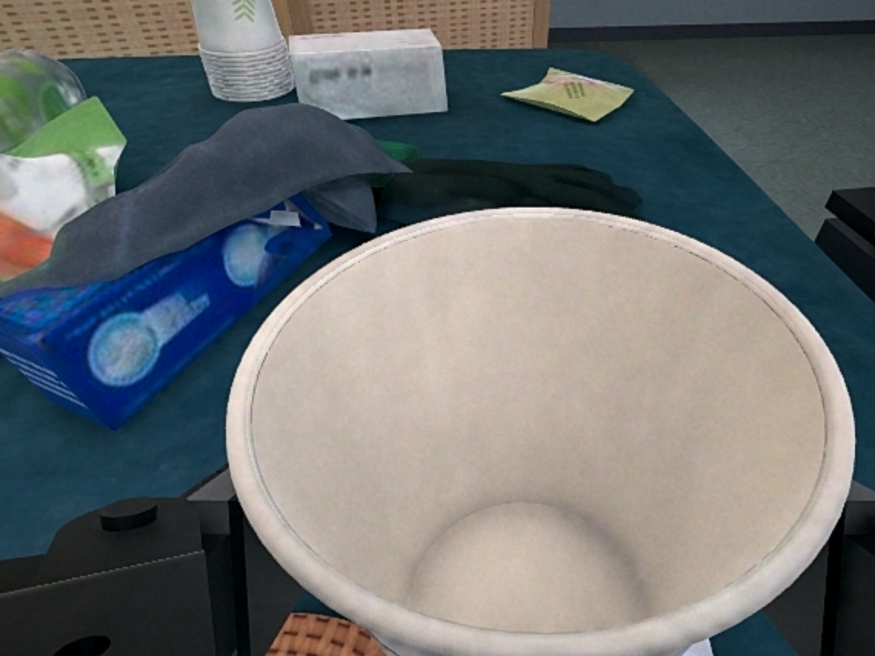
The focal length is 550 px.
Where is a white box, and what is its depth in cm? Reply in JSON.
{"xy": [374, 76], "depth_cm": 48.2}
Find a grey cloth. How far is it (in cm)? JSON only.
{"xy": [200, 197], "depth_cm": 25.2}
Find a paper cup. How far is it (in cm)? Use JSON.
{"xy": [591, 521], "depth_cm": 13.5}
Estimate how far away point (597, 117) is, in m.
0.499
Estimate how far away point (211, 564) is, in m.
0.059
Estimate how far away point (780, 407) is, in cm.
7.2
